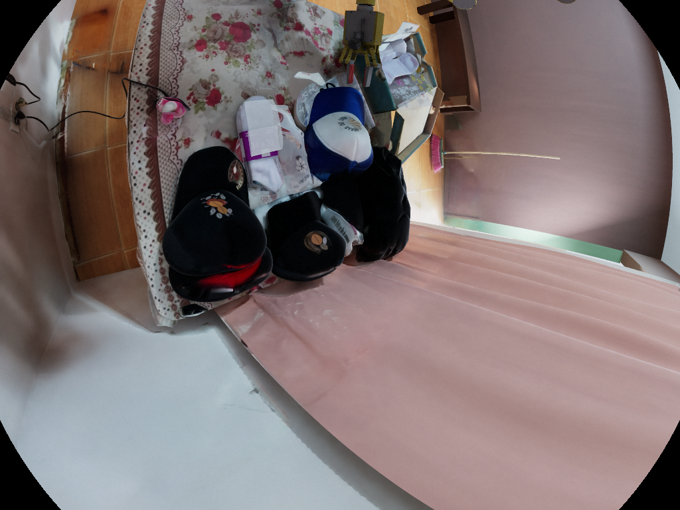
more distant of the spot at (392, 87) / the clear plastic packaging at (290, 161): The spot at (392, 87)
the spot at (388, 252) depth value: 86 cm
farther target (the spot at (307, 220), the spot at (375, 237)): The spot at (375, 237)
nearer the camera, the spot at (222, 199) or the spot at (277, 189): The spot at (222, 199)
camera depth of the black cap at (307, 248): 59 cm
